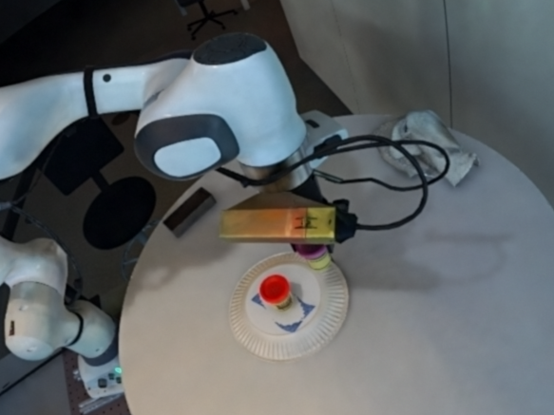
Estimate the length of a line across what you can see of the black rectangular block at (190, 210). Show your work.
Actual span ≈ 12.8 cm
Edges: (169, 231), (210, 192)
Apparent span = √((210 - 169)² + (231 - 192)²) = 57 px
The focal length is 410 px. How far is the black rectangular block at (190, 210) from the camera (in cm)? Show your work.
Depth = focal length × actual span / apparent span = 410 × 12.8 / 57 = 92.1 cm
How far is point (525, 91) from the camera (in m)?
0.853
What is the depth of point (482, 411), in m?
0.537
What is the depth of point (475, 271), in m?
0.656
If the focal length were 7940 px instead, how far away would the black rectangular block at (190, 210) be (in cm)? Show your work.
Depth = focal length × actual span / apparent span = 7940 × 12.8 / 57 = 1783.0 cm
